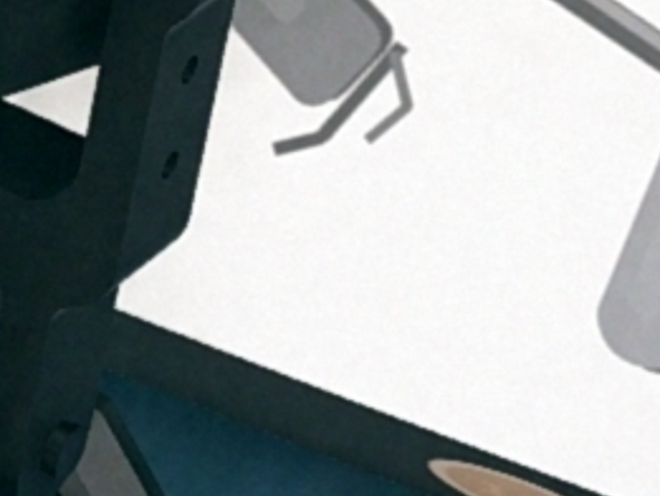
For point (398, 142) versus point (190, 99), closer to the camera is point (190, 99).
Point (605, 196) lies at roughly 0.65 meters from the camera.
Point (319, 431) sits 0.66 meters from the camera.
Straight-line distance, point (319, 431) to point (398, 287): 0.02 meters.
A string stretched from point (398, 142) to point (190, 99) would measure 0.14 meters.
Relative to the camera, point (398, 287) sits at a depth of 0.65 meters.
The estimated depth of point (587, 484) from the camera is 0.65 meters.
